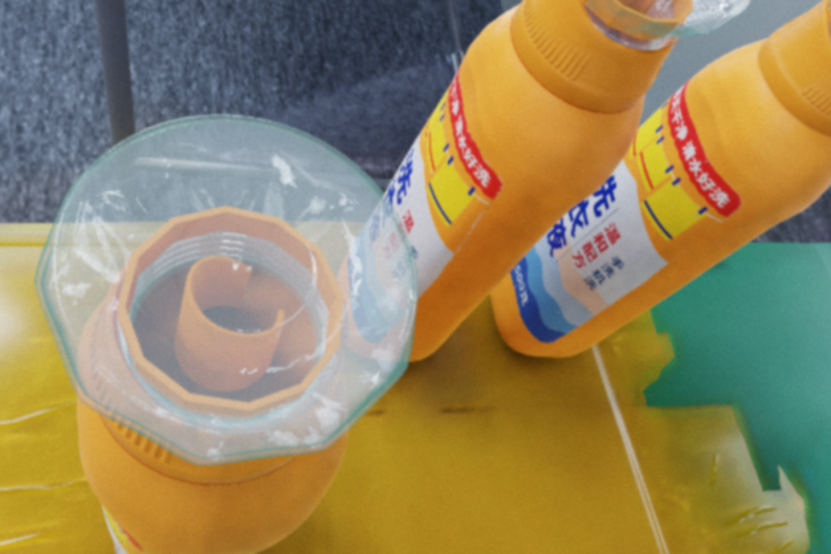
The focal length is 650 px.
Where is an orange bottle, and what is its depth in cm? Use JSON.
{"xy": [464, 196], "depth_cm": 27.4}
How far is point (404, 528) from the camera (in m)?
0.395
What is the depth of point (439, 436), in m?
0.427
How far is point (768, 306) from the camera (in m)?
0.576
